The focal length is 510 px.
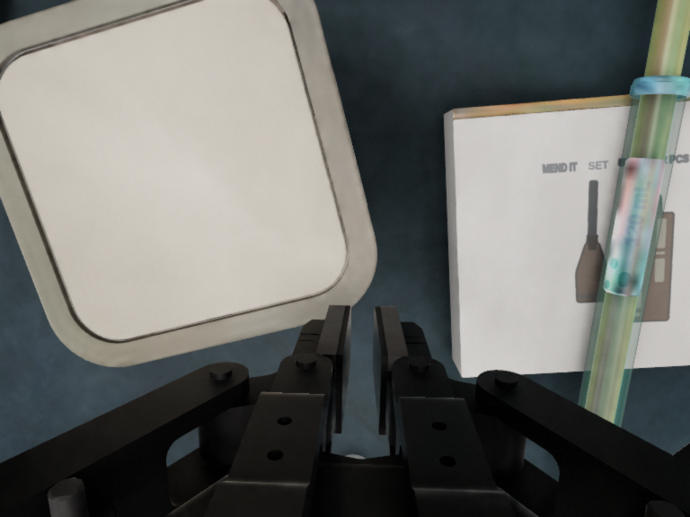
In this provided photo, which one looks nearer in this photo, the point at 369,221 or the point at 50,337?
the point at 369,221

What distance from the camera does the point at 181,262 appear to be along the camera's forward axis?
0.655 feet

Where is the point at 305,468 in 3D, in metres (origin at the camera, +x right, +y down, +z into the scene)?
(-0.006, 0.031, 0.075)

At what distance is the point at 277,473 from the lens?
74 millimetres

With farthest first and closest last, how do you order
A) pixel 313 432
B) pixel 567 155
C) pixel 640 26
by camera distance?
pixel 640 26, pixel 567 155, pixel 313 432

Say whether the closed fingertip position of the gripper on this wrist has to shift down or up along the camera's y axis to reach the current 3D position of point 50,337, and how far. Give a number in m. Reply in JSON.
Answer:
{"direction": "down", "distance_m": 0.033}

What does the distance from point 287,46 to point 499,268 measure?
0.647 ft

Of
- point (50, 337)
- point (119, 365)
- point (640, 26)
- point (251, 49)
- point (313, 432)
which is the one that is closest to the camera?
point (313, 432)

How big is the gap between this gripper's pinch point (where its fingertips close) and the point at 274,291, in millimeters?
58

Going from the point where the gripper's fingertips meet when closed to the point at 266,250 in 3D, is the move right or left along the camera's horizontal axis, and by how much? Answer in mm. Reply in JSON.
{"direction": "left", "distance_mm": 36}

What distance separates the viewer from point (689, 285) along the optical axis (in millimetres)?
313

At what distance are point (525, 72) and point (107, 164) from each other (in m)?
0.263

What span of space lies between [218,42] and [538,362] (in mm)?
267

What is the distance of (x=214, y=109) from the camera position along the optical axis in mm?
187

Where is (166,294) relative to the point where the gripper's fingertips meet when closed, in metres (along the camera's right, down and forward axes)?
(-0.076, -0.012, 0.048)

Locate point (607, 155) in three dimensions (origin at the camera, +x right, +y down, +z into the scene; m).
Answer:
(0.155, -0.061, 0.300)

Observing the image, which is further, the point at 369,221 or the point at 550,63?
the point at 550,63

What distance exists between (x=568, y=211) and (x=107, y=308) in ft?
0.845

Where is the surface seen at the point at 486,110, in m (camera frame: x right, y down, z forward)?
(0.083, -0.087, 0.298)

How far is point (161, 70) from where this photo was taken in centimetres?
18.5

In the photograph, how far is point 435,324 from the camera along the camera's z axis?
0.367m

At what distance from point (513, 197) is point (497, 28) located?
112 mm

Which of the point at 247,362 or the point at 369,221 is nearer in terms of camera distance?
the point at 369,221

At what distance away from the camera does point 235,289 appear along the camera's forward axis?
0.658 ft

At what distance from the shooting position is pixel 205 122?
0.617 feet

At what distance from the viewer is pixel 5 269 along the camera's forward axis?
0.374 meters

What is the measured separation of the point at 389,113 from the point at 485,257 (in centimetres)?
11.4
